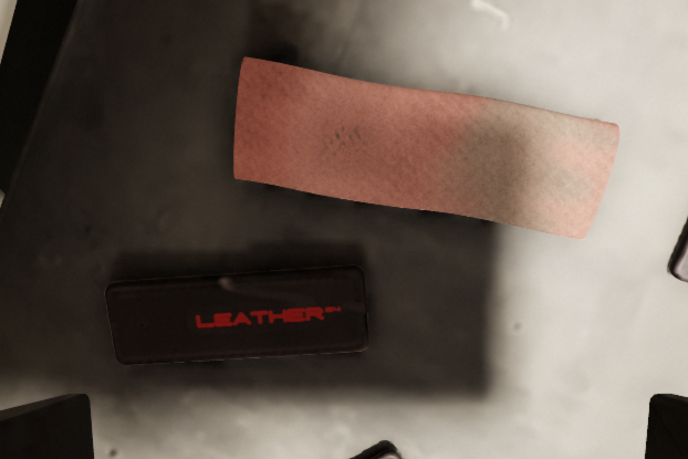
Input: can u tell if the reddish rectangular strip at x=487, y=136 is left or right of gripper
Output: right
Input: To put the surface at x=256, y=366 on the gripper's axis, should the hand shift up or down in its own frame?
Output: down
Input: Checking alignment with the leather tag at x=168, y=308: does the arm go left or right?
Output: left
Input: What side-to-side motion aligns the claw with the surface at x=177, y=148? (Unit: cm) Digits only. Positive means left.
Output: 4.4
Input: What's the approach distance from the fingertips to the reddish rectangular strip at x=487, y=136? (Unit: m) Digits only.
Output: 0.050
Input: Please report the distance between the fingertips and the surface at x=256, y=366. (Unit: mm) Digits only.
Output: 69
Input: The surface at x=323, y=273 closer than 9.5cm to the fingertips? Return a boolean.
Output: True
